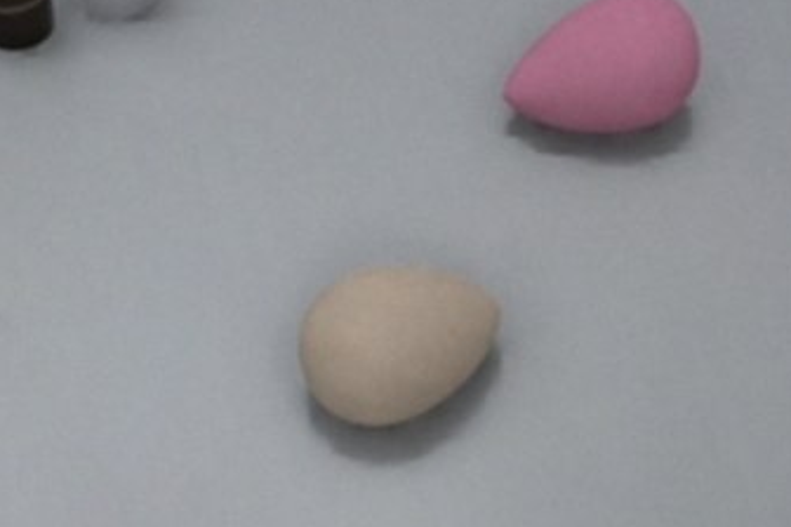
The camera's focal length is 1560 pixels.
Prompt: Determine the distance from the beige makeup sponge located at (347, 332) to the pink makeup sponge located at (582, 71). Answer in a sentence.
Response: The distance is about 11.9 cm.

Prompt: How wide should I open the fingers to get around the pink makeup sponge located at (582, 71)? Answer in a sentence.
Response: I'd put it at 5.2 cm.

Prompt: Not the length, the width: how wide is the beige makeup sponge located at (347, 332)? Tell me briefly.
Response: Best guess: 4.6 cm.

